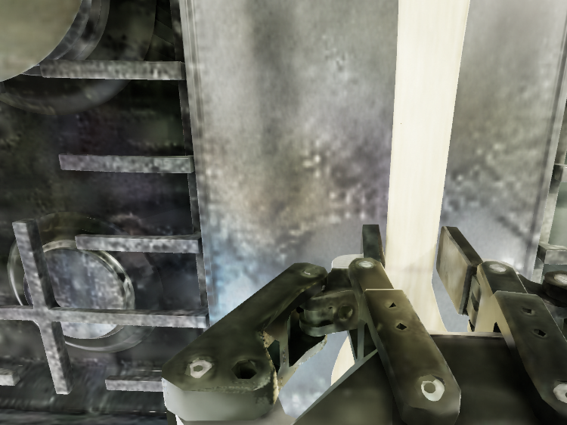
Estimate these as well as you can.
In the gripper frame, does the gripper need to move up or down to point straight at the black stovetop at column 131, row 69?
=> up
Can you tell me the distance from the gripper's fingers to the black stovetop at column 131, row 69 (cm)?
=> 19.4
